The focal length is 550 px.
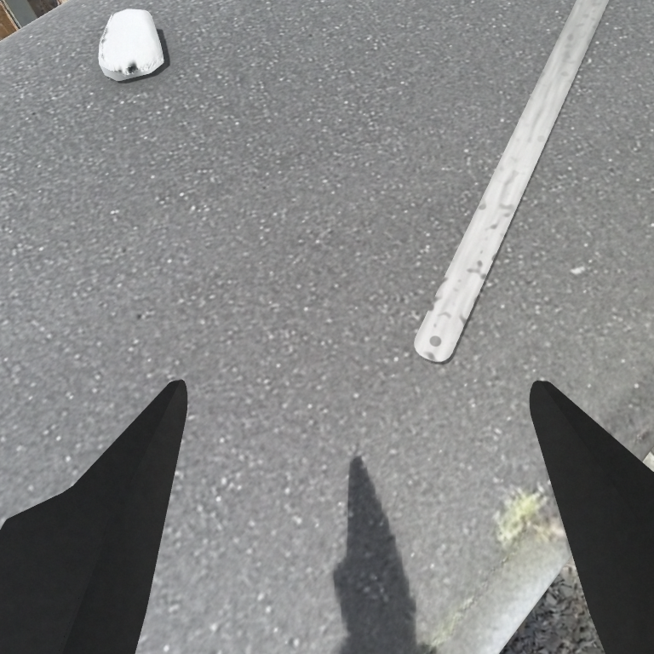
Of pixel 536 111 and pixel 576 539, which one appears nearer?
pixel 576 539

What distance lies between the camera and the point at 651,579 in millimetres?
60

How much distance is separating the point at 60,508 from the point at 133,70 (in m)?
0.234

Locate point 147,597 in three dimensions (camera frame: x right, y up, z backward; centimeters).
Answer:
(-2.5, -3.7, -7.5)

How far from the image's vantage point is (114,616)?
63 millimetres

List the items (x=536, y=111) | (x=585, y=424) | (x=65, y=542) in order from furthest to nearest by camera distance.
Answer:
(x=536, y=111)
(x=585, y=424)
(x=65, y=542)

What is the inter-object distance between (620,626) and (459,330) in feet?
0.416

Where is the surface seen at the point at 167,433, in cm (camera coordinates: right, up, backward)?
(-2.5, -1.6, -8.5)

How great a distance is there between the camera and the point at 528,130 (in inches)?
8.79

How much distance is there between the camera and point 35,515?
0.209 feet

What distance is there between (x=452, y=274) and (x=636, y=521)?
14.1 centimetres

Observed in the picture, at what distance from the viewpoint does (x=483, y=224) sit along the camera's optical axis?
0.675ft

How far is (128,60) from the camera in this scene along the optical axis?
0.242 meters

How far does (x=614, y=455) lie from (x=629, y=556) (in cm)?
1.4

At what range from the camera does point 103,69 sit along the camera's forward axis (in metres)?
0.248

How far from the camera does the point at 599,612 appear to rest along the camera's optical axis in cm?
7.2

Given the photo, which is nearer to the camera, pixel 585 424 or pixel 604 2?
pixel 585 424
